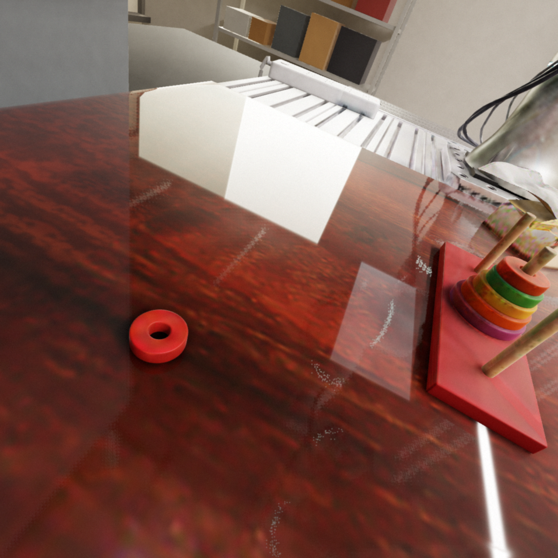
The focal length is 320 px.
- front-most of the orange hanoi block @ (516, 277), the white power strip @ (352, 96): The orange hanoi block.
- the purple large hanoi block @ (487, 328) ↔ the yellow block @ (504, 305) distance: 0.018 metres.
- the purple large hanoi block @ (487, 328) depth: 0.210 metres.
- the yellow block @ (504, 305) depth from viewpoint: 0.203 metres.
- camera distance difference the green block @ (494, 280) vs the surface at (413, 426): 0.051 metres.
